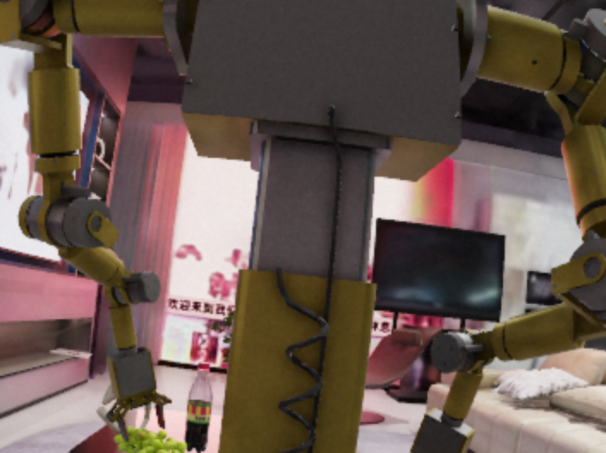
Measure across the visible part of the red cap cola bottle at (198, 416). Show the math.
Real span ≈ 20.6 cm
Edges: (195, 449), (203, 370)
Span in pixels = √((203 - 195)² + (449 - 370)²) = 79 px
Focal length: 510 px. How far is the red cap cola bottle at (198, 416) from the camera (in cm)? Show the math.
Depth = focal length × real span / span in pixels = 510 × 20.6 / 79 = 133.0 cm
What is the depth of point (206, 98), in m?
0.504
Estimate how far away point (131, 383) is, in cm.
106.6
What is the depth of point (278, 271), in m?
0.477
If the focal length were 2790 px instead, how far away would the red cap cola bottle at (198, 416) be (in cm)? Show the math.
Depth = focal length × real span / span in pixels = 2790 × 20.6 / 79 = 727.5 cm
